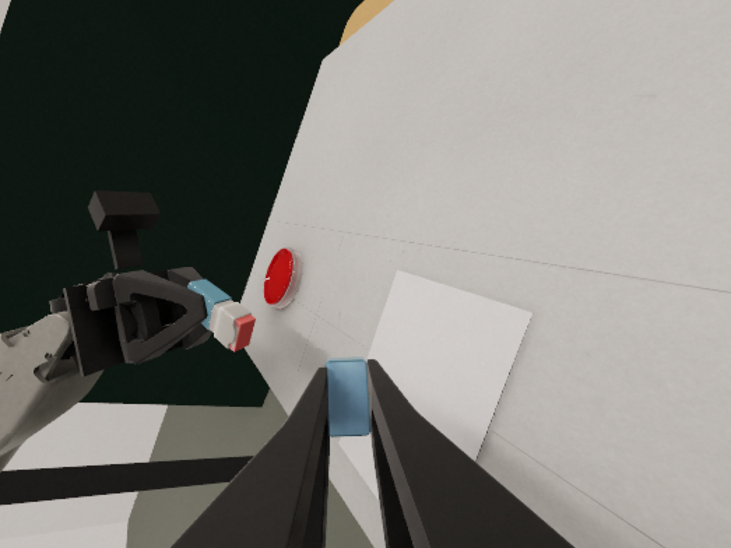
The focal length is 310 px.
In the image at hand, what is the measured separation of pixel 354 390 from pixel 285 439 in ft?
0.136

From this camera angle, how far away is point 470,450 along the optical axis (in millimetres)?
175

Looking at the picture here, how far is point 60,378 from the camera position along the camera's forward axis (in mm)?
284

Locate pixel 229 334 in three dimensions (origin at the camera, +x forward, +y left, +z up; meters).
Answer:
(0.190, 0.087, -0.041)

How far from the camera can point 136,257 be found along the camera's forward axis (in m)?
0.258

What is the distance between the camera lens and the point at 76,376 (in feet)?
0.994

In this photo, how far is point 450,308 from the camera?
0.206m

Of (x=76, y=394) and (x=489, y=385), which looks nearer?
(x=489, y=385)

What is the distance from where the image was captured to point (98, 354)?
217 millimetres

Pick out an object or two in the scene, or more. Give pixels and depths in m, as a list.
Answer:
- small blue block (348, 407): 0.104 m

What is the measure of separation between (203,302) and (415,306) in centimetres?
14.5

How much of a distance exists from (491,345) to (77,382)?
40.9 centimetres

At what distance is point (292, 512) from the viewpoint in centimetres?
4.8

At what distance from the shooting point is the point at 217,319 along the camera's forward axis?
0.194 m

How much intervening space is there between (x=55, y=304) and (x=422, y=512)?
1.283 feet

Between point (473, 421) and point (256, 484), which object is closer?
point (256, 484)

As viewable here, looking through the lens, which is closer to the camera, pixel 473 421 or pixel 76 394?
pixel 473 421

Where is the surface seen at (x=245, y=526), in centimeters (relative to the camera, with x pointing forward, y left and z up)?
(4.5, 1.8, -3.7)
